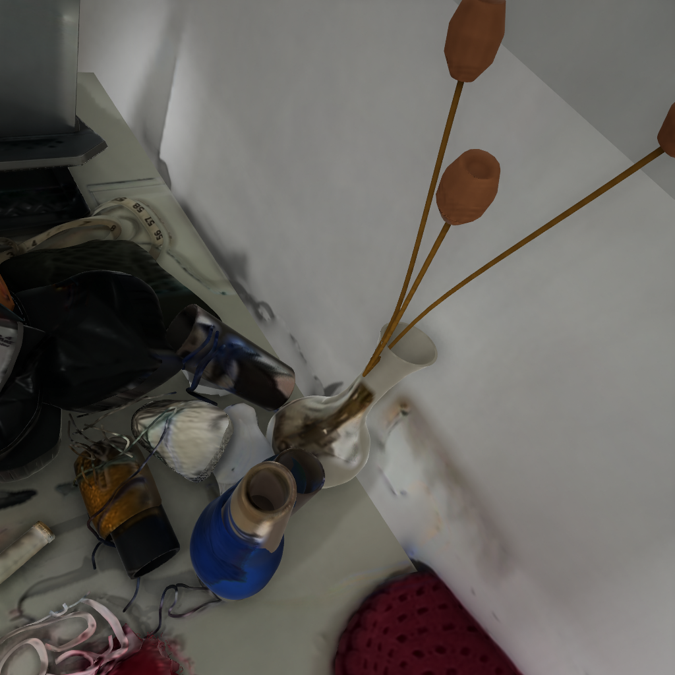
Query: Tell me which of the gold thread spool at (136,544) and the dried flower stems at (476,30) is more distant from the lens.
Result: gold thread spool
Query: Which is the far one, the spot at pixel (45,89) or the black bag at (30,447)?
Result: spot at pixel (45,89)
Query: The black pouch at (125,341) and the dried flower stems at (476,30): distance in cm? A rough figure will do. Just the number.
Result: 35
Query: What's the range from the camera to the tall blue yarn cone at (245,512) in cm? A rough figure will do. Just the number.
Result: 34
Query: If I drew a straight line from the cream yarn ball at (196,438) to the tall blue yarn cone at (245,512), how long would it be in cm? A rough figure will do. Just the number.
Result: 14
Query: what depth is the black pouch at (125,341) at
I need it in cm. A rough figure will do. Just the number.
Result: 44
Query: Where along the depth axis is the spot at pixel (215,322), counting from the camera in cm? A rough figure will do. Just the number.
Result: 49
